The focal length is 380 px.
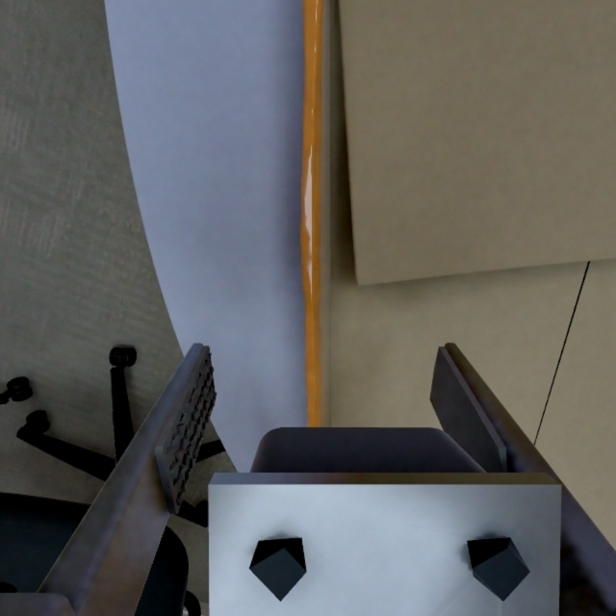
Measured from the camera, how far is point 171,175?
0.560ft

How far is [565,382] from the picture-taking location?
0.211 m

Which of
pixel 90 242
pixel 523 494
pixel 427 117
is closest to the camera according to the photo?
pixel 523 494

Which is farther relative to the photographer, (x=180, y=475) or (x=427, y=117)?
(x=427, y=117)

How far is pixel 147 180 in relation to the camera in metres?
0.171

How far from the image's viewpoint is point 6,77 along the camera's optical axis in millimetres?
780

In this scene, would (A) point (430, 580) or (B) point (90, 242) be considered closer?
(A) point (430, 580)

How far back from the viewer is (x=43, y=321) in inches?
40.20

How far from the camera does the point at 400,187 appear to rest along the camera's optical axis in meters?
0.151

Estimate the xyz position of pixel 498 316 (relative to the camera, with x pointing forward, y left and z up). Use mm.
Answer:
(193, -96, -4)

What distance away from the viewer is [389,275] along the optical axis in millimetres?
160

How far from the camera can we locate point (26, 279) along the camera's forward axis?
96.9cm

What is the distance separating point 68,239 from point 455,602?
3.569 ft

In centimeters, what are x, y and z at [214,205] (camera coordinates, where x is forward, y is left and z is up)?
(17.6, 4.3, 4.7)

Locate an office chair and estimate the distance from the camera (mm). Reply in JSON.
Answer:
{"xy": [22, 391], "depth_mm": 1064}

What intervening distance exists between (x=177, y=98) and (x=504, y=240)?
0.149 metres

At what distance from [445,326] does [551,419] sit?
94 millimetres

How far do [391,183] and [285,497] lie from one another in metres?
0.141
